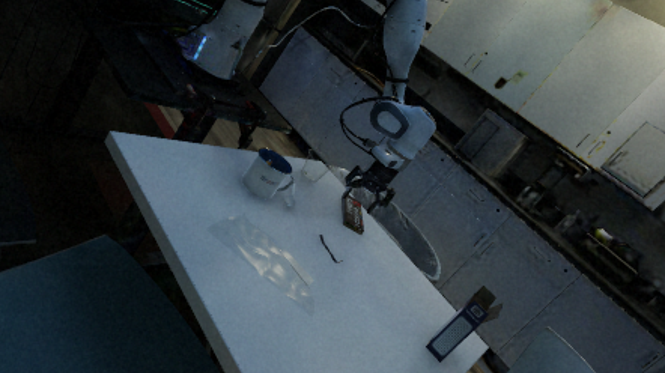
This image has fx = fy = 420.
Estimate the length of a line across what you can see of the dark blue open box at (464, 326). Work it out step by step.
Physical size: about 19.7 cm
Edges: (435, 356), (494, 296)
Apparent size = sqrt((494 - 435)^2 + (356 - 296)^2) = 84 px
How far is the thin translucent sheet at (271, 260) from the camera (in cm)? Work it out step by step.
Physical size: about 23.6 cm
Edges: (222, 219), (312, 294)
Apparent size = sqrt((312 - 222)^2 + (294 - 219)^2) = 117 px
Depth = focal length * physical size / apparent size = 420 * 23.6 / 117 = 84.7 cm
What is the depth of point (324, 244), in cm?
102.8
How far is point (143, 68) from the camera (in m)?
1.10
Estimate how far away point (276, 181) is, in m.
1.01
